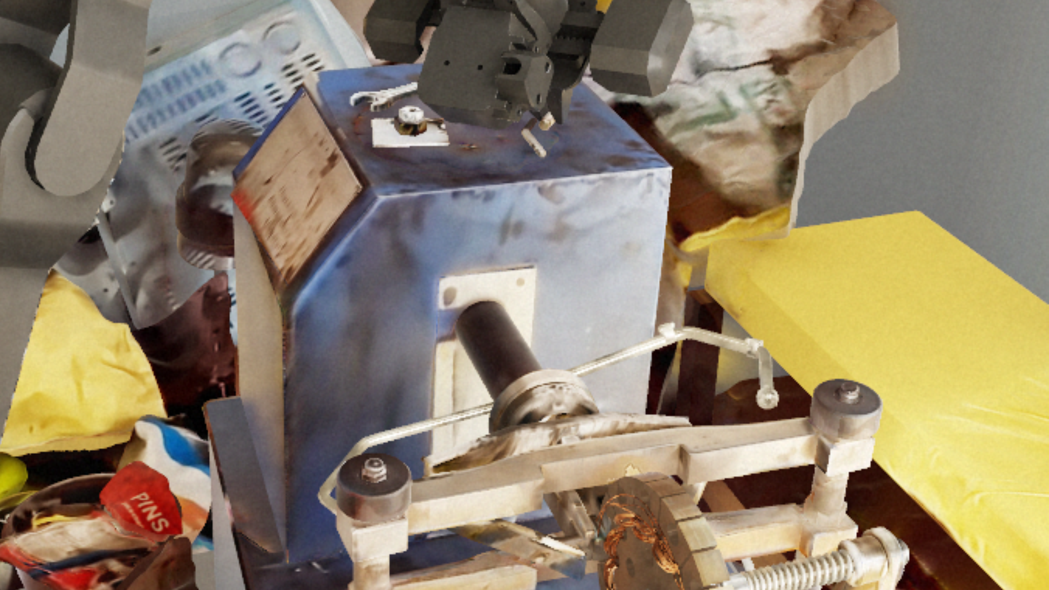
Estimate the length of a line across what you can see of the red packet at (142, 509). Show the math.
Actual size ≈ 5.3 cm
Endpoints: (124, 528), (168, 483)
Apparent size = sqrt((168 - 124)^2 + (528 - 483)^2) = 63 px
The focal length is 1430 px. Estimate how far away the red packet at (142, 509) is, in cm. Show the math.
Distance = focal length * actual size / apparent size = 1430 * 5.3 / 63 = 120.3 cm
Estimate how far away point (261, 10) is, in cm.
168.5
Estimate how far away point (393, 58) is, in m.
0.844
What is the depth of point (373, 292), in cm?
85.2
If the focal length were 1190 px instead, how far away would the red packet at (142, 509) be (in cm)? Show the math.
Distance = focal length * actual size / apparent size = 1190 * 5.3 / 63 = 100.1 cm
